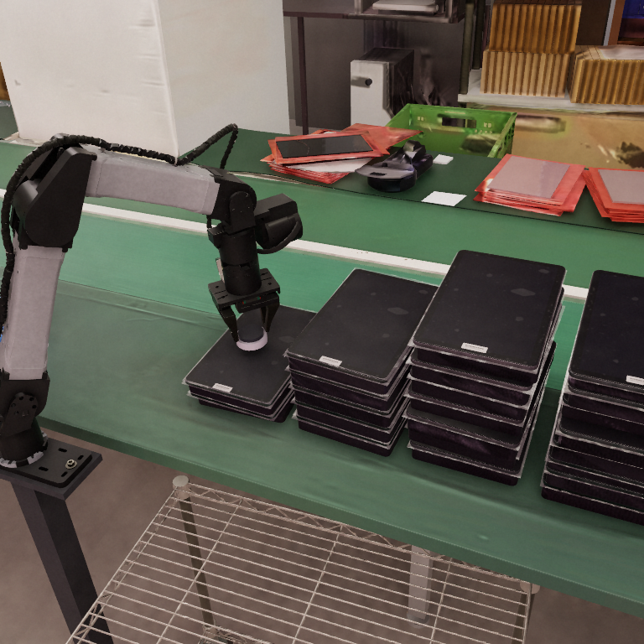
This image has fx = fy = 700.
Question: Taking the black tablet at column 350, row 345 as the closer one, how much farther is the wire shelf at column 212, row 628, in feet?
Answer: approx. 1.4 ft

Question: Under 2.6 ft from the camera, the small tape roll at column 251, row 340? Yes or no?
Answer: no

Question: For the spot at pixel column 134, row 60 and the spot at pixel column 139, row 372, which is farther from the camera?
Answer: the spot at pixel column 134, row 60

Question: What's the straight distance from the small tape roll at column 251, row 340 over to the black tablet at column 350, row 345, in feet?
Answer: approx. 0.7 ft

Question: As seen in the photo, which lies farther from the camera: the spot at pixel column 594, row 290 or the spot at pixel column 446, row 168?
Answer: the spot at pixel column 446, row 168

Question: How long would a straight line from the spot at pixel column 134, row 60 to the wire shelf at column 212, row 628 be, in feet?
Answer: approx. 4.9 ft

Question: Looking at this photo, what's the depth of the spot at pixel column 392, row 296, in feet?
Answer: approx. 3.6 ft

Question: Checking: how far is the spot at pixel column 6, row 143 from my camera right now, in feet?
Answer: approx. 7.4 ft

